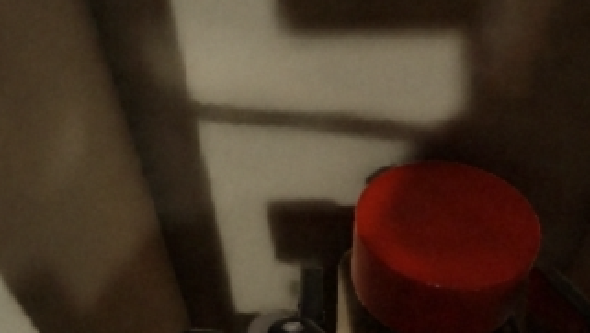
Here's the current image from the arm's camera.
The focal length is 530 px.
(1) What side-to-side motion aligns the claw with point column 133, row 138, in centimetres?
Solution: left: 9.0cm
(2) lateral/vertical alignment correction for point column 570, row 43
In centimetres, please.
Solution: right: 4.1cm; up: 7.6cm
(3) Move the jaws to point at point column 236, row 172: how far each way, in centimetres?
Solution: left: 6.1cm; up: 3.5cm
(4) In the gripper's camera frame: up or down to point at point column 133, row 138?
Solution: up
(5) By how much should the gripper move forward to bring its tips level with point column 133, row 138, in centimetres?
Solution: 0.6cm
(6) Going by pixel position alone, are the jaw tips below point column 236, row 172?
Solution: yes
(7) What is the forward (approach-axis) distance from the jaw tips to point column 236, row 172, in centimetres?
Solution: 1.6cm
